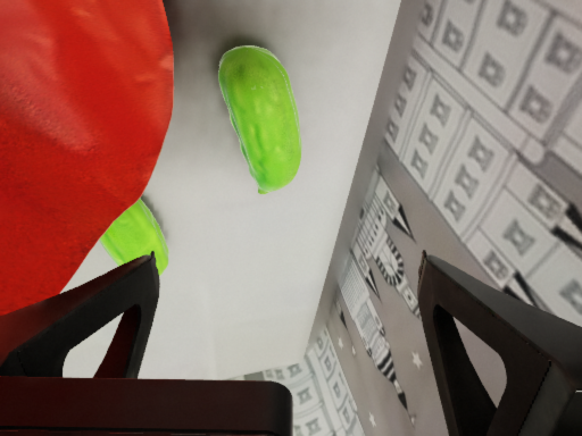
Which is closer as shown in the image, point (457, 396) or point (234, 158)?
point (457, 396)

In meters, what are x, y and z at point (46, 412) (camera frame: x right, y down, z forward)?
(-0.036, 0.029, 0.065)

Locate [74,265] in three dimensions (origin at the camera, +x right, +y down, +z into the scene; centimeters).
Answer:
(-9.2, 2.0, 18.6)

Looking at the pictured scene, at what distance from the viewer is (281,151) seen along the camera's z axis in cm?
30.7

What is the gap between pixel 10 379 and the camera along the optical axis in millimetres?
70

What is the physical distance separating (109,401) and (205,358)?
593mm

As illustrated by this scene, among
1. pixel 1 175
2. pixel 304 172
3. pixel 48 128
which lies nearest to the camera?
pixel 1 175

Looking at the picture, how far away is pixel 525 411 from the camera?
84mm

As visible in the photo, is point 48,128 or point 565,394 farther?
point 48,128

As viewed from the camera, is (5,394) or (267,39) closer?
(5,394)

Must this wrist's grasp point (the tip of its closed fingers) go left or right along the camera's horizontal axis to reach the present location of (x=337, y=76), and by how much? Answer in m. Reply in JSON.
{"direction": "right", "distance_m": 0.036}

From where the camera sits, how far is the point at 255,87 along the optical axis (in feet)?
0.874

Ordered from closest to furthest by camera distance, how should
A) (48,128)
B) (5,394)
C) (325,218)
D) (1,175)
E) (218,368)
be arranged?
1. (5,394)
2. (1,175)
3. (48,128)
4. (325,218)
5. (218,368)

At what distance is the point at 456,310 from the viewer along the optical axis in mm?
115

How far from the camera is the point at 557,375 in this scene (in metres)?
0.075

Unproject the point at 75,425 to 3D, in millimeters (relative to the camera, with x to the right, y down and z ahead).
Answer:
(-31, 30, 63)

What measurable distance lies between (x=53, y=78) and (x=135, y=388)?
0.763 feet

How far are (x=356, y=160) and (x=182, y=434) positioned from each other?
14.12 inches

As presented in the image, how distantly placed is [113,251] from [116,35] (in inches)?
6.58

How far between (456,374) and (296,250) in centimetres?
36.3

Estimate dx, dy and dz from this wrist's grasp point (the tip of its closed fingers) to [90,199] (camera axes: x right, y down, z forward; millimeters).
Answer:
(-99, -27, 70)

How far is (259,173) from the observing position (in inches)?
12.93

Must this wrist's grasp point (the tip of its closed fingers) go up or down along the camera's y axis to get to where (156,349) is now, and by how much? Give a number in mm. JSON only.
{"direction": "down", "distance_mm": 152}

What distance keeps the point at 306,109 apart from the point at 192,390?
11.74 inches

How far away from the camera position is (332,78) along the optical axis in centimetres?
32.8

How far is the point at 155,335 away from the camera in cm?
54.0

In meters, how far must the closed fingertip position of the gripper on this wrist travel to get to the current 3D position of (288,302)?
0.430
